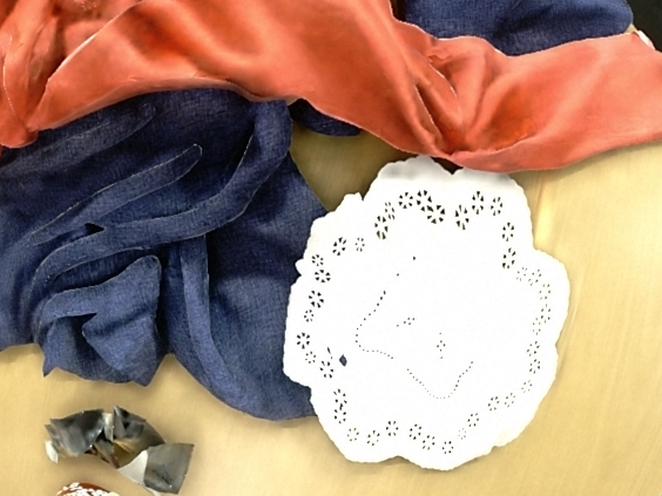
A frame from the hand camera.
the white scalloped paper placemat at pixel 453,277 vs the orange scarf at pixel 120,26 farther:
the white scalloped paper placemat
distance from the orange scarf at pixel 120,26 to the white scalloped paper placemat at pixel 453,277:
0.291 m
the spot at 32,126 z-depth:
0.268 m
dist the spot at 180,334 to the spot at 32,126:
0.188 m
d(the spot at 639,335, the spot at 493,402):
0.159 m
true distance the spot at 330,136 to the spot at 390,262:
0.108 m
